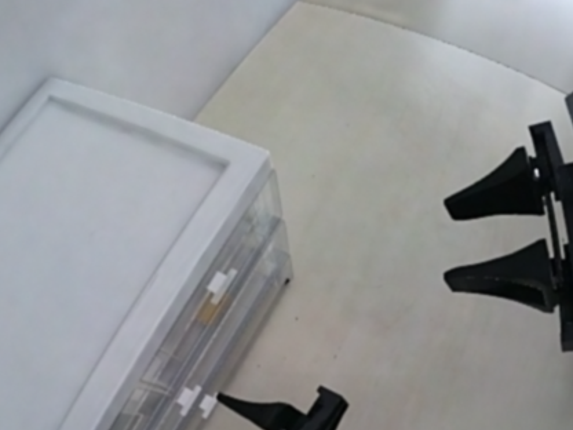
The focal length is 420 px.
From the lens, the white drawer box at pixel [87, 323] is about nine inches away.
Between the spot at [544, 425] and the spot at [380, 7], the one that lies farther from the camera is the spot at [380, 7].
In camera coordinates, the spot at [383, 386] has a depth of sixteen inches.
